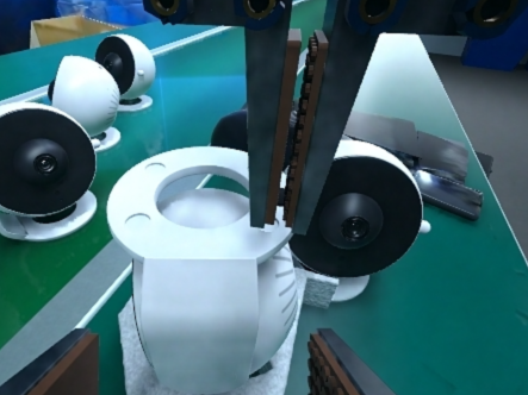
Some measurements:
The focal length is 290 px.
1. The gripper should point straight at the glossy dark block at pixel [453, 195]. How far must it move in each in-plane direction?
28.3cm to the right and 4.8cm up.
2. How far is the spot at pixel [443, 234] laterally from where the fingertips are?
24.5cm to the right.
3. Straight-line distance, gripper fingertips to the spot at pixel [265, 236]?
4.8cm.
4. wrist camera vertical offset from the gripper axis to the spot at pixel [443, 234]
0.6cm up.
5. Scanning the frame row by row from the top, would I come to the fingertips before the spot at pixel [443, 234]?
No.
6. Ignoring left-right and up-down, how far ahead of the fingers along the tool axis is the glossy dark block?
26.4cm.
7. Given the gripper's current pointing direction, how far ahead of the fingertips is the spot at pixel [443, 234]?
23.0cm.
